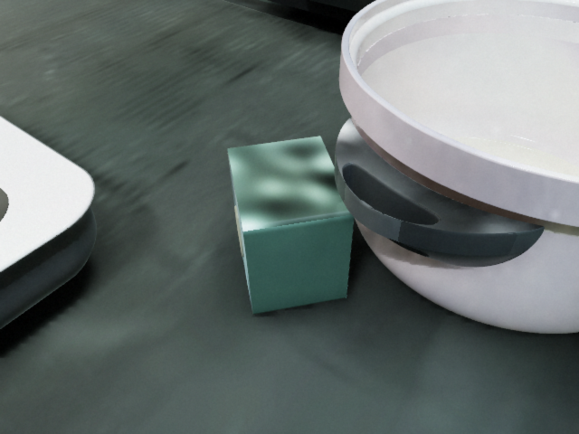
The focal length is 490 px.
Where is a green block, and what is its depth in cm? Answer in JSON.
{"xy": [304, 246], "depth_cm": 13.2}
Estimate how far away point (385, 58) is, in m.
0.172
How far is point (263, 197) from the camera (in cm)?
13.2
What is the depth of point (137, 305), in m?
0.154
